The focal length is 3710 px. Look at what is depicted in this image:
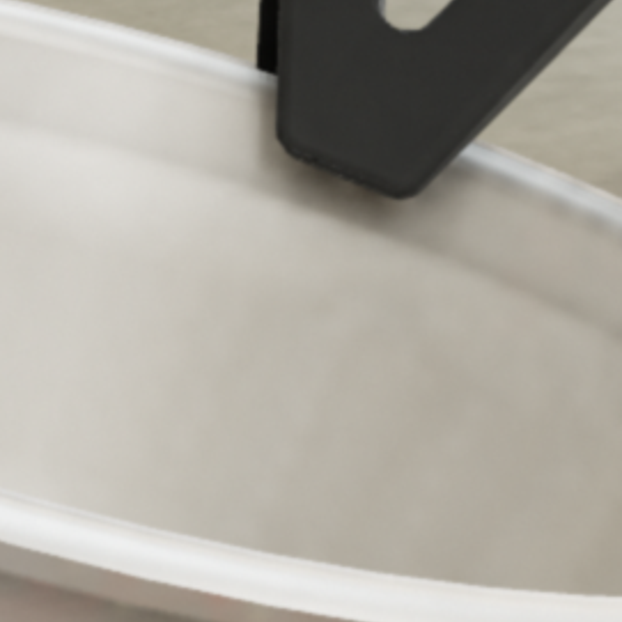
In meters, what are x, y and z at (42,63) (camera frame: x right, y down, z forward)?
(-0.026, -0.024, 0.362)

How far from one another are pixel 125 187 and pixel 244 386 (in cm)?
2.3

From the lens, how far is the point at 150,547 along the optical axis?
0.23m

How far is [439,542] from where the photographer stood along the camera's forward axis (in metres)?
0.35

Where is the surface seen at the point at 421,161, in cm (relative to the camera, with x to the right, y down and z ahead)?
(1.1, -1.4, 35.6)

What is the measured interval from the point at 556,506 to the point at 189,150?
5.3cm

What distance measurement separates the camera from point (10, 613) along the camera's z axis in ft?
0.78

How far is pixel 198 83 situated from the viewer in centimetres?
36.4

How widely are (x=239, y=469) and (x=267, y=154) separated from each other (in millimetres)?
31

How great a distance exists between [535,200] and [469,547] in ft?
0.11

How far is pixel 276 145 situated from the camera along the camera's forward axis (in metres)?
0.36

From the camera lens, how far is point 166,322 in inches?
14.23

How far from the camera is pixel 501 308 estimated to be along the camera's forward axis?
0.35 meters

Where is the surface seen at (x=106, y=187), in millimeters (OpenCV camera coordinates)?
(-20, -12, 362)

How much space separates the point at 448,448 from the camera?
35.2cm

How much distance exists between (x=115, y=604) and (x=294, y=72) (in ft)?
0.42

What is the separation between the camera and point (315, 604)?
23.1cm
